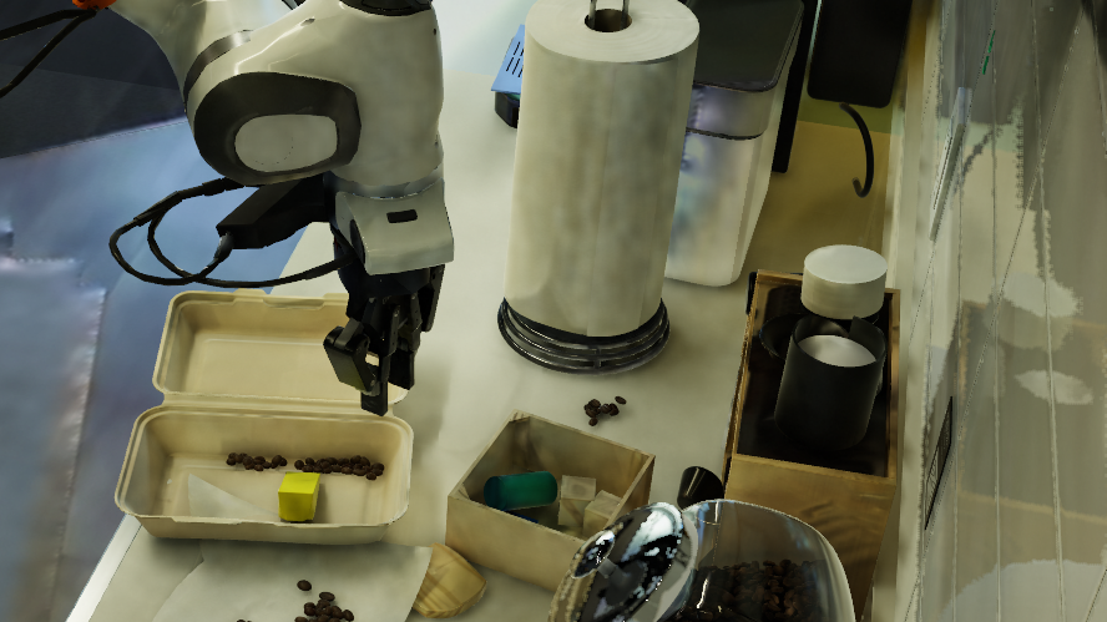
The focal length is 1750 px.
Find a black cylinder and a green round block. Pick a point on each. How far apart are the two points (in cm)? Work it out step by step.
Black cylinder: pixel (827, 399), depth: about 122.6 cm
Green round block: pixel (514, 492), depth: about 144.1 cm
Offset in the image plane: about 22.3 cm
Depth offset = 144.1 - 122.6 = 21.5 cm
Straight-line distance = sqrt(offset in the image plane^2 + depth offset^2) = sqrt(22.3^2 + 21.5^2) = 31.0 cm
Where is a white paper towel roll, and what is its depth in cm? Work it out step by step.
Pixel: (582, 272)
Opposite edges: (514, 158), (679, 172)
Apparent size = sqrt((679 - 514)^2 + (172 - 158)^2) = 166 px
Actual size: about 14.6 cm
Distance from the camera = focal length * actual size / apparent size = 1750 * 14.6 / 166 = 153.9 cm
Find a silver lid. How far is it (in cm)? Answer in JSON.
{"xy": [652, 561], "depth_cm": 118.4}
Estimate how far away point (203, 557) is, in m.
1.432
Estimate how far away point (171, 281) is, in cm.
122.3
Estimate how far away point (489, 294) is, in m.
1.743
